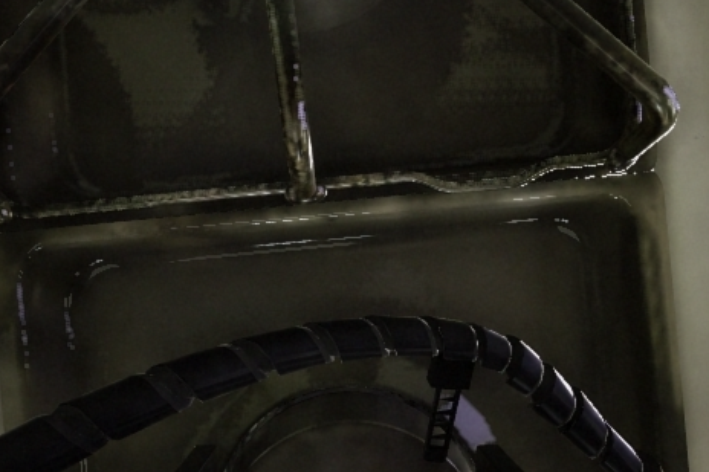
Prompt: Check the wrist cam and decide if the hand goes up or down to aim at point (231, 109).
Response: Up.

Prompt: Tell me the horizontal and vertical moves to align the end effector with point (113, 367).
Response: 8.8 cm to the left, then 3.1 cm up.

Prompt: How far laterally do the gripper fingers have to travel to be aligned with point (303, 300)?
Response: 1.6 cm to the left.

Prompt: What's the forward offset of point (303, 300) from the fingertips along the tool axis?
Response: 0.8 cm.

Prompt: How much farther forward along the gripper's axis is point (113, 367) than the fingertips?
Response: 0.9 cm.

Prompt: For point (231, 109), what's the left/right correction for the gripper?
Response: 4.3 cm to the left.

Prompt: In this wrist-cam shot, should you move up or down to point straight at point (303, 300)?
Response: Up.

